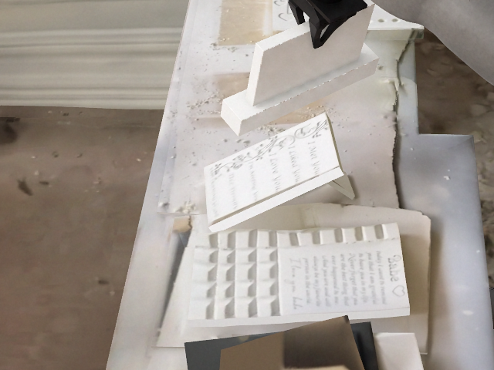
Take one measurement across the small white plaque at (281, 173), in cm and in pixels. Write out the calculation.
Physical size ≈ 19.6 cm
Opposite edges: (206, 198), (339, 155)
Size in the image = √((339 − 206)² + (198 − 155)²) = 140 px
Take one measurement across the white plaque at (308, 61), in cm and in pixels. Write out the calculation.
Physical size ≈ 23.5 cm
Opposite edges: (223, 100), (365, 35)
Size in the image = √((365 − 223)² + (100 − 35)²) = 156 px
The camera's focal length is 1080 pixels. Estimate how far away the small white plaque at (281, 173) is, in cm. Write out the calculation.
Depth = focal length × physical size / size in the image = 1080 × 19.6 / 140 = 151.2 cm
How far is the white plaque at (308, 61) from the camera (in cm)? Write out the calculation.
Depth = focal length × physical size / size in the image = 1080 × 23.5 / 156 = 162.7 cm
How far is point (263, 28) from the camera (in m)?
1.833
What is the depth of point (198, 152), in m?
1.602
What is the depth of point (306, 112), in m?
1.661
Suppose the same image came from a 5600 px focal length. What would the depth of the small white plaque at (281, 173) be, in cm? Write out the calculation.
Depth = focal length × physical size / size in the image = 5600 × 19.6 / 140 = 784.0 cm
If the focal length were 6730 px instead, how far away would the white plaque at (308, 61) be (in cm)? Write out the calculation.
Depth = focal length × physical size / size in the image = 6730 × 23.5 / 156 = 1013.8 cm
